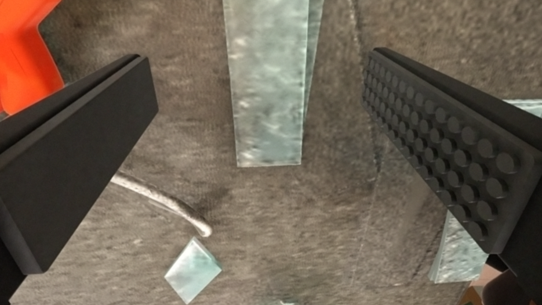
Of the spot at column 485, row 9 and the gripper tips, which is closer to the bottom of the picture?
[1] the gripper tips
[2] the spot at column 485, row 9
1
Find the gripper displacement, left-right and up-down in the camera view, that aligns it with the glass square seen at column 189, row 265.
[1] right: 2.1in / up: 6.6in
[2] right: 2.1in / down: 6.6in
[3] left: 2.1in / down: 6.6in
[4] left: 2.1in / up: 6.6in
3
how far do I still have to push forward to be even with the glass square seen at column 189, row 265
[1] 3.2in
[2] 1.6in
2
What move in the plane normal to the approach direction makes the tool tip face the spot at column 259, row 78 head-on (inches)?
right: 0.0in / down: 0.6in
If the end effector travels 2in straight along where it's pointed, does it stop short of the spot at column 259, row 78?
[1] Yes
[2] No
2
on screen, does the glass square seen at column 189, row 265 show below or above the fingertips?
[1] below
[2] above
1
